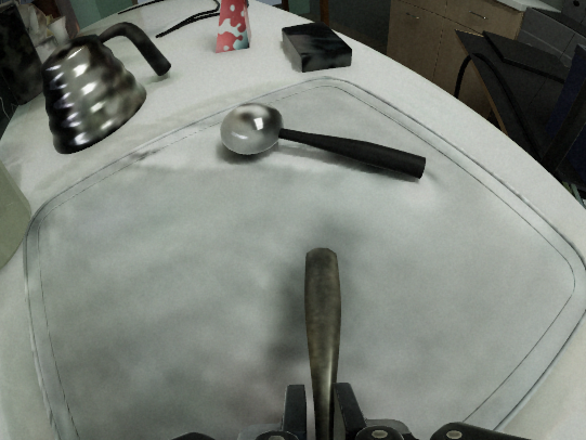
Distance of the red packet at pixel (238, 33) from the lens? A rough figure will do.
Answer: 40 cm
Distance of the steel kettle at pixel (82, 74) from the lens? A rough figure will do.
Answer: 27 cm
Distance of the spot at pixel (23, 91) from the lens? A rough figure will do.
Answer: 46 cm
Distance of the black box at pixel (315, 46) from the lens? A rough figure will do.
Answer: 35 cm
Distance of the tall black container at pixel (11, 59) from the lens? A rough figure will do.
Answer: 39 cm
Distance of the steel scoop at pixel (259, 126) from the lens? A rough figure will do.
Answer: 23 cm
